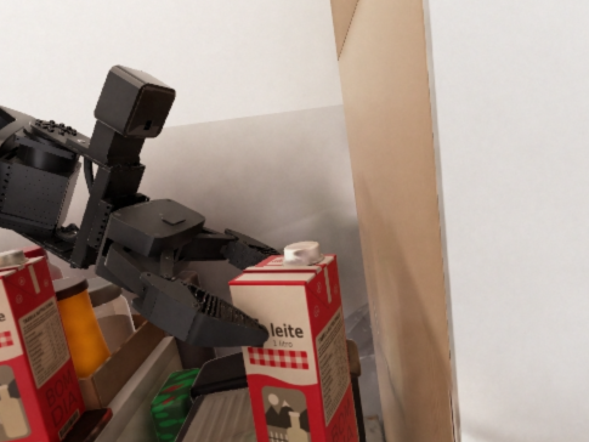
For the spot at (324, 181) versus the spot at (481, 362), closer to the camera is the spot at (481, 362).
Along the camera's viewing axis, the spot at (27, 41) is 67 cm out.
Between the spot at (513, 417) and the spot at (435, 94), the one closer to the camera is the spot at (435, 94).
